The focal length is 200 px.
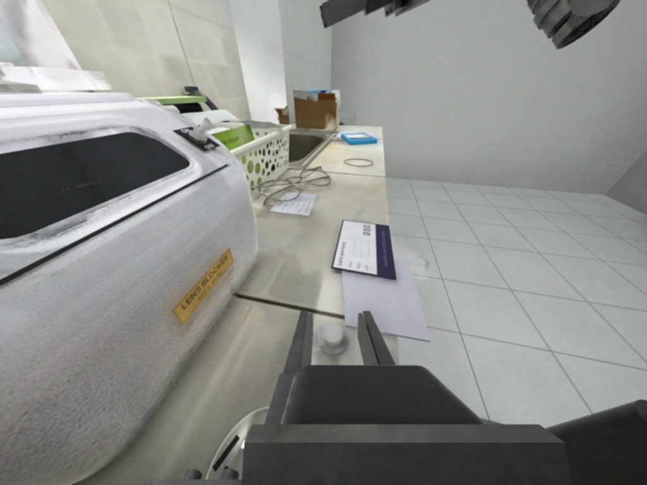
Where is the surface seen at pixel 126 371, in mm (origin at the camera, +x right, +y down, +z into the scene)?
(-77, 50, 76)

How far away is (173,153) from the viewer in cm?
13.1

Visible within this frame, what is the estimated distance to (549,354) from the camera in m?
0.954

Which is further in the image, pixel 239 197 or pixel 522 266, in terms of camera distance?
pixel 522 266

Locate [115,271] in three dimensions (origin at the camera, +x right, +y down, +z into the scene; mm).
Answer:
(-73, 10, 69)

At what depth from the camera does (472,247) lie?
1598 mm

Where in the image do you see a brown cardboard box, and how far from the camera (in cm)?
(307, 114), 76.4 cm

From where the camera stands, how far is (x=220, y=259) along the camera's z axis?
12.1 centimetres

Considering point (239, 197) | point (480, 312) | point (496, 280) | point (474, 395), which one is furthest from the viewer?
point (496, 280)

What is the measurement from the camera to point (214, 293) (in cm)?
12.4

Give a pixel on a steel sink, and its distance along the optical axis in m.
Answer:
(313,140), 0.741 m

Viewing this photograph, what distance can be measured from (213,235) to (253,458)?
115mm

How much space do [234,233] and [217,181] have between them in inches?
1.36

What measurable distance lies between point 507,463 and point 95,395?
112 millimetres

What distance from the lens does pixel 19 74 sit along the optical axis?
4.27 inches

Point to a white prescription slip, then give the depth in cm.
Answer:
[308,199], 29.1 cm

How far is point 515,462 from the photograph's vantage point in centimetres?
1.6

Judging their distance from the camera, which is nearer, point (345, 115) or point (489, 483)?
point (489, 483)

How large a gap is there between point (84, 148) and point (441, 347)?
4.198ft

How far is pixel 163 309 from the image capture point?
3.47 inches
